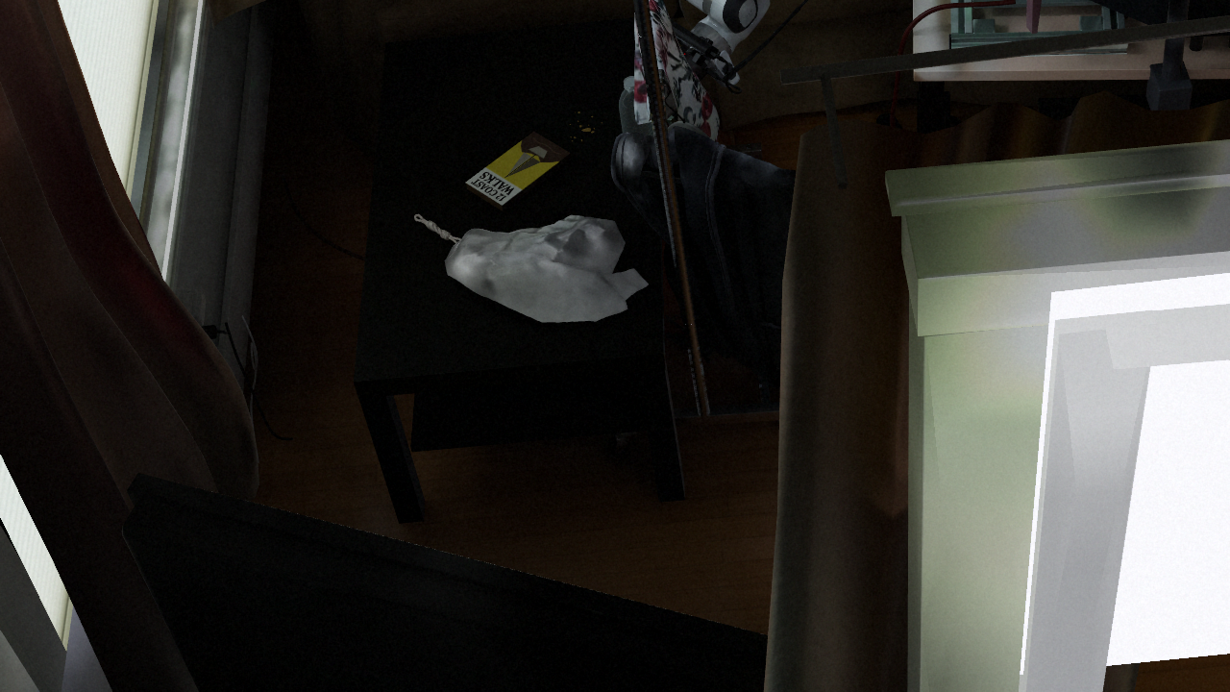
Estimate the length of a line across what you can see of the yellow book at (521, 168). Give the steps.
True size ≈ 18.7 cm
Edges: (482, 198), (555, 144)
Size in the image = √((555 − 482)² + (198 − 144)²) = 91 px
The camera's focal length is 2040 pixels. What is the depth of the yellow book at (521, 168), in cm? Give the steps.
Distance = focal length × true size / size in the image = 2040 × 18.7 / 91 = 419.2 cm
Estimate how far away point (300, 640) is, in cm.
260.8
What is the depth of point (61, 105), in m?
2.54
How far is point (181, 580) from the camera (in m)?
2.59
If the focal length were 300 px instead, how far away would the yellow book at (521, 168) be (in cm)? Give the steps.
Distance = focal length × true size / size in the image = 300 × 18.7 / 91 = 61.6 cm
